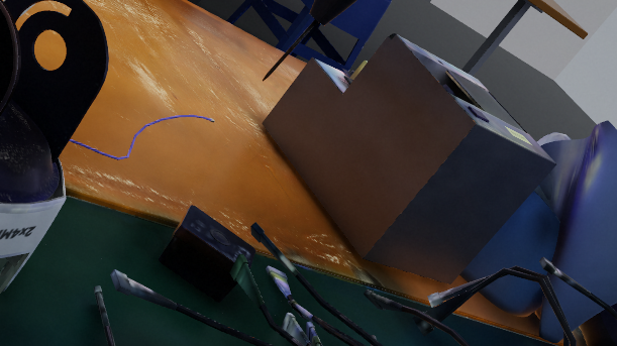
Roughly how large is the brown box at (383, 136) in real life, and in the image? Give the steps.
Actual size: about 22.6 cm
Edge pixels: (304, 66), (494, 234)
Size in pixels = sqrt((494 - 304)^2 + (234 - 66)^2) = 254 px
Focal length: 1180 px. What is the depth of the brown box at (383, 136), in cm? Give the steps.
Distance = focal length * actual size / size in pixels = 1180 * 22.6 / 254 = 105.0 cm
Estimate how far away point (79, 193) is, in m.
0.74
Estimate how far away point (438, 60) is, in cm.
104.0
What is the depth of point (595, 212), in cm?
107.1
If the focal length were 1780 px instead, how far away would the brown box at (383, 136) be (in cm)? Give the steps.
Distance = focal length * actual size / size in pixels = 1780 * 22.6 / 254 = 158.4 cm
